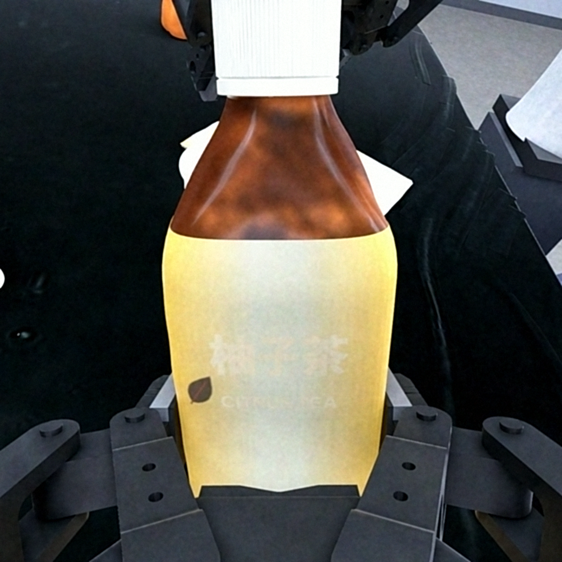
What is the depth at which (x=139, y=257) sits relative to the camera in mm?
355

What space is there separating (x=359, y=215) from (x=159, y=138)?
415 mm

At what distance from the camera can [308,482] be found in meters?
0.122

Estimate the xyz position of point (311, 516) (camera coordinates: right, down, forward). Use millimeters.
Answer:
(5, 42, 77)

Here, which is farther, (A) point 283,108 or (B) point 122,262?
(B) point 122,262

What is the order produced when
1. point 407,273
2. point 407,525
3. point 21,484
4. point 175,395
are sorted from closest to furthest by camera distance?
1. point 407,525
2. point 21,484
3. point 175,395
4. point 407,273

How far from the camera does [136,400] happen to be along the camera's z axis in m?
0.279

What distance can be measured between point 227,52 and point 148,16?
26.66 inches

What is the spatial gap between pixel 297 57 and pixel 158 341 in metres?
0.252

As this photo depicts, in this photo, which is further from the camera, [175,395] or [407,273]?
[407,273]

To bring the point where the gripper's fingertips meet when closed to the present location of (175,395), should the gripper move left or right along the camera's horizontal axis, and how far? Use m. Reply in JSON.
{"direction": "left", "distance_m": 0.030}

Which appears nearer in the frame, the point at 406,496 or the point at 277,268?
the point at 406,496

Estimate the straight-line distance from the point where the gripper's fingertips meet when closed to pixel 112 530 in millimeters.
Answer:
153

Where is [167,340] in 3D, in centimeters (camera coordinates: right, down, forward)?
(-8.1, 4.2, 31.1)

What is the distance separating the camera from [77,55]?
0.540 meters

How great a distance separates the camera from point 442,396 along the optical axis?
1.060 ft

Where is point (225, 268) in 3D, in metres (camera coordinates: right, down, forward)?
(-0.012, -0.003, 0.097)

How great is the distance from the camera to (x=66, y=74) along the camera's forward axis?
0.507 metres

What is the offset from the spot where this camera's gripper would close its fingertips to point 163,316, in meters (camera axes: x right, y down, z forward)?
(-0.087, -0.011, 0.170)

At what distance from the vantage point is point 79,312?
0.312m

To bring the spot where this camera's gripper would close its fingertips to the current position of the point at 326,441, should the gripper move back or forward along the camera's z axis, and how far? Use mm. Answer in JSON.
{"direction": "back", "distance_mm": 38}

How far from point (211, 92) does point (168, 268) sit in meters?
0.154

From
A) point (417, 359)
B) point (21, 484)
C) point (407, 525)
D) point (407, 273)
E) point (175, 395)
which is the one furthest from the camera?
point (407, 273)

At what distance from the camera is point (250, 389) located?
10.9 centimetres

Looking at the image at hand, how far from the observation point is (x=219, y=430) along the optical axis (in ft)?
0.377

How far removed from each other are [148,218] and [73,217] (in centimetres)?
6.0
